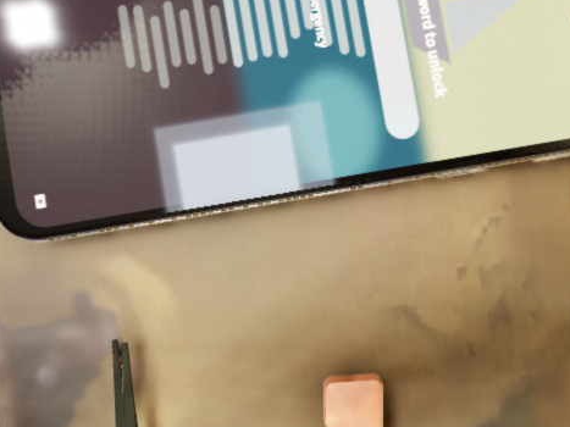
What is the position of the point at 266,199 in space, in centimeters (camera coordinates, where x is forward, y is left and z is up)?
(11.9, 0.4, 0.3)

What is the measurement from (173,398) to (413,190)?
7.0 centimetres

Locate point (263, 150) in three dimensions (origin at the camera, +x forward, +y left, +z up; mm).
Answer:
(119, 5, 13)

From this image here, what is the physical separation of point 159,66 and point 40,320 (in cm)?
6.3

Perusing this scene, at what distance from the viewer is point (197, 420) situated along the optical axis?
12.8cm

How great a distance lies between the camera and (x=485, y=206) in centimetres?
12.6

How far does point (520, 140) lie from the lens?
11.6cm

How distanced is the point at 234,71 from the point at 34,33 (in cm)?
4.3

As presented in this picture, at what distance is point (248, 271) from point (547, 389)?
7.1 cm

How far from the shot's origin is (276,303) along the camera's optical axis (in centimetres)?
12.8

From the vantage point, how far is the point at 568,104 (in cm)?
11.5

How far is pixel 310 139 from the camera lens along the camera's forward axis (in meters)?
0.118

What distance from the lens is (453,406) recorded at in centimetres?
12.5

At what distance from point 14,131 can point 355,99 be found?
2.83 inches

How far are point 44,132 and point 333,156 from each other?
0.200ft

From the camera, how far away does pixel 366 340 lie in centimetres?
12.7

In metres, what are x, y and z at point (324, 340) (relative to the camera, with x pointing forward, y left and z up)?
(0.127, -0.009, -0.028)

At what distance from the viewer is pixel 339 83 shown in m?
0.118
